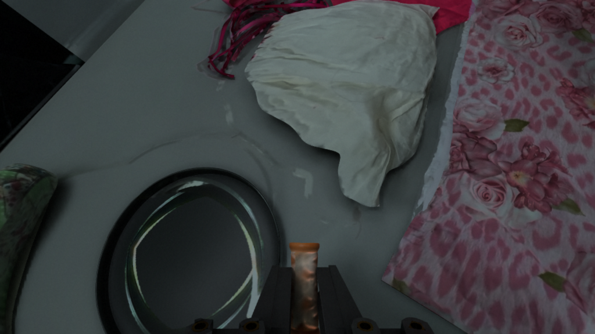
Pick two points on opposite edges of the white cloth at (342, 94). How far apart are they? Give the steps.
Real size ~ 21.4 cm
Endpoints: (244, 74), (426, 111)
Apparent size = sqrt((426 - 244)**2 + (111 - 74)**2) = 186 px
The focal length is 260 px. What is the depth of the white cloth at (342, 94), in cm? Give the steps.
Distance from the camera = focal length * real size / apparent size = 260 * 21.4 / 186 = 29.9 cm
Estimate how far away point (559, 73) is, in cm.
29.2
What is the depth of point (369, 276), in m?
0.244
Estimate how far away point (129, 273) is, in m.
0.277
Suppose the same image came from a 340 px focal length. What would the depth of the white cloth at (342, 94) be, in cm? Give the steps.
Distance from the camera = focal length * real size / apparent size = 340 * 21.4 / 186 = 39.1 cm
